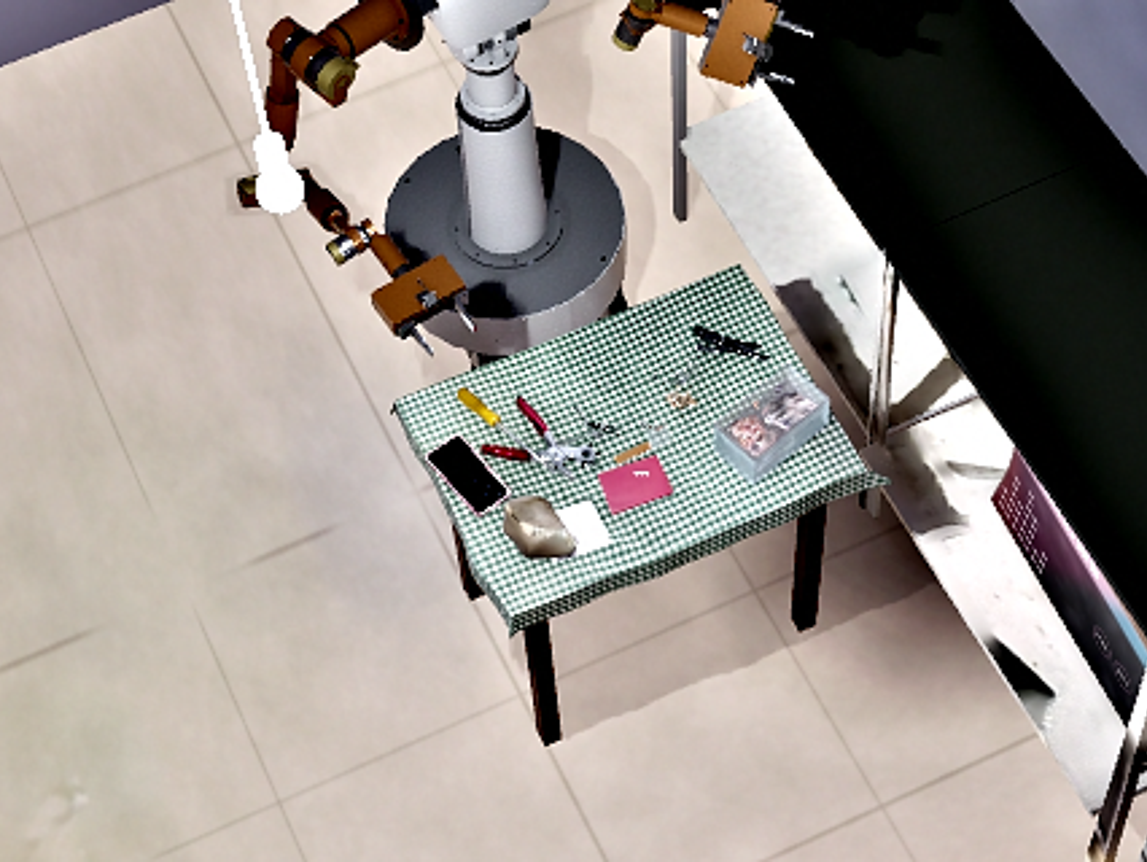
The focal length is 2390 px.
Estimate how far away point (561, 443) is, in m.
4.575
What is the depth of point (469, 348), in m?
5.328
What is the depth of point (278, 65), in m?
4.438
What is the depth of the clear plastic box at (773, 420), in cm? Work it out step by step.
Physical size ≈ 21.9 cm
Endpoints: (725, 460), (815, 386)
Apparent size = √((815 − 725)² + (460 − 386)²) = 117 px
Distance from the camera = focal length × physical size / apparent size = 2390 × 21.9 / 117 = 447.4 cm
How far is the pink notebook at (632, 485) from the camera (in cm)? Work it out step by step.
Physical size ≈ 12.3 cm
Endpoints: (603, 495), (664, 475)
Apparent size = √((664 − 603)² + (495 − 475)²) = 64 px
Distance from the camera = focal length × physical size / apparent size = 2390 × 12.3 / 64 = 459.3 cm
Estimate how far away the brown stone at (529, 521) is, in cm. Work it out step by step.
Physical size ≈ 13.7 cm
Endpoints: (512, 498), (557, 557)
Apparent size = √((557 − 512)² + (557 − 498)²) = 74 px
Distance from the camera = focal length × physical size / apparent size = 2390 × 13.7 / 74 = 442.5 cm
